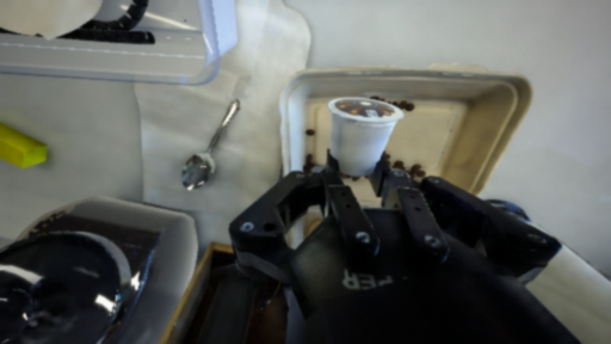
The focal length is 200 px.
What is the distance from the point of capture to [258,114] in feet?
0.786

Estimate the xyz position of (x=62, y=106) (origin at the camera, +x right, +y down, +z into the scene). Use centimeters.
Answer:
(-29.3, -7.9, 24.1)

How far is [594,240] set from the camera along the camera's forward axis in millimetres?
342

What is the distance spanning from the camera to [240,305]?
296 millimetres

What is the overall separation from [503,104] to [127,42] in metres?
0.374

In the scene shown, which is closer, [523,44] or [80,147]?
[523,44]

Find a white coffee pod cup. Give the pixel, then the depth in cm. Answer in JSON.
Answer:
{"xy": [353, 116], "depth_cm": 12.0}

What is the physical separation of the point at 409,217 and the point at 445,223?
0.174 ft

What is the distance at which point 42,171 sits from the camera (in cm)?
28.7

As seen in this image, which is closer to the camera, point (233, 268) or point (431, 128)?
point (431, 128)

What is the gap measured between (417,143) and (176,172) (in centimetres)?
33.0

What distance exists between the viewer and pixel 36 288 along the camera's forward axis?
172 millimetres

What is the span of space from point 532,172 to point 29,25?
578 millimetres

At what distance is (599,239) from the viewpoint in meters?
0.341

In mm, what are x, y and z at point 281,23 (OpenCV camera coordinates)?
(-24, -146, 196)

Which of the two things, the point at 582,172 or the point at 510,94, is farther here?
the point at 582,172

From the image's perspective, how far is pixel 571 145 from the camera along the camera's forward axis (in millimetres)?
257

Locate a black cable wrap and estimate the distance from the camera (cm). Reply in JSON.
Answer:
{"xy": [129, 36], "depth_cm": 18.3}

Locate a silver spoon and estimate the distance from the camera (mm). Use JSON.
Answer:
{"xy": [191, 179], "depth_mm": 275}

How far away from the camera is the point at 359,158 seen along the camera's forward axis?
136mm
